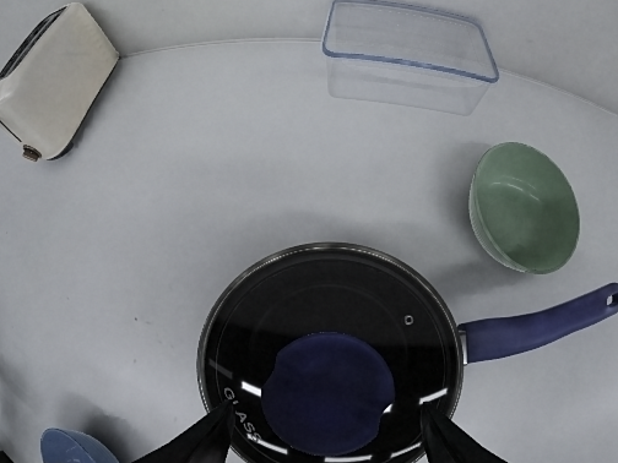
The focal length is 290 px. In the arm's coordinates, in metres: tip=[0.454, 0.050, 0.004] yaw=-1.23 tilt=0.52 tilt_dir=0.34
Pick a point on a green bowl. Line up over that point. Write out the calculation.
Green bowl: pixel (532, 239)
Spot straight below the gripper: (327, 405)
Gap right in the image ≈ 0.221 m
Gap up in the image ≈ 0.108 m
Image right, in the arm's axes = (cos(yaw), sin(yaw)) = (cos(-1.23), sin(-1.23)) = (0.334, -0.942)
Image up, in the arm's axes = (-sin(yaw), cos(yaw)) = (0.942, 0.334)
Move = gap right · image right + gap up · image up = 0.221 · (0.334, -0.942) + 0.108 · (0.942, 0.334) = (0.176, -0.172) m
New position = tip + move = (0.454, 0.050) + (0.176, -0.172) = (0.630, -0.122) m
Distance to move = √(0.176² + (-0.172)²) = 0.246 m
Lined up to begin with (within 0.02 m)? 0.246 ≥ 0.02, so no
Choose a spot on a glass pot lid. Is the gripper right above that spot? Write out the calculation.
Glass pot lid: pixel (294, 337)
Spot straight below the gripper: (327, 405)
Gap right in the image ≈ -0.018 m
Gap up in the image ≈ 0.032 m
Image right, in the arm's axes = (cos(yaw), sin(yaw)) = (cos(-1.23), sin(-1.23)) = (0.334, -0.942)
Image up, in the arm's axes = (-sin(yaw), cos(yaw)) = (0.942, 0.334)
Move = gap right · image right + gap up · image up = -0.018 · (0.334, -0.942) + 0.032 · (0.942, 0.334) = (0.024, 0.028) m
New position = tip + move = (0.454, 0.050) + (0.024, 0.028) = (0.478, 0.078) m
Distance to move = √(0.024² + 0.028²) = 0.037 m
Lined up (within 0.02 m)? 0.037 ≥ 0.02, so no
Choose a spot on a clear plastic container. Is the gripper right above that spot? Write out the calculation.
Clear plastic container: pixel (407, 70)
Spot straight below the gripper: (327, 405)
Gap right in the image ≈ 0.079 m
Gap up in the image ≈ 0.272 m
Image right, in the arm's axes = (cos(yaw), sin(yaw)) = (cos(-1.23), sin(-1.23)) = (0.334, -0.942)
Image up, in the arm's axes = (-sin(yaw), cos(yaw)) = (0.942, 0.334)
Move = gap right · image right + gap up · image up = 0.079 · (0.334, -0.942) + 0.272 · (0.942, 0.334) = (0.283, 0.016) m
New position = tip + move = (0.454, 0.050) + (0.283, 0.016) = (0.737, 0.066) m
Distance to move = √(0.283² + 0.016²) = 0.283 m
Lined up (within 0.02 m)? 0.283 ≥ 0.02, so no
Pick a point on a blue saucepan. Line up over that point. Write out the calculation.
Blue saucepan: pixel (483, 342)
Spot straight below the gripper: (327, 405)
Gap right in the image ≈ 0.108 m
Gap up in the image ≈ 0.019 m
Image right, in the arm's axes = (cos(yaw), sin(yaw)) = (cos(-1.23), sin(-1.23)) = (0.334, -0.942)
Image up, in the arm's axes = (-sin(yaw), cos(yaw)) = (0.942, 0.334)
Move = gap right · image right + gap up · image up = 0.108 · (0.334, -0.942) + 0.019 · (0.942, 0.334) = (0.054, -0.095) m
New position = tip + move = (0.454, 0.050) + (0.054, -0.095) = (0.508, -0.045) m
Distance to move = √(0.054² + (-0.095)²) = 0.109 m
Lined up to begin with (within 0.02 m)? 0.109 ≥ 0.02, so no
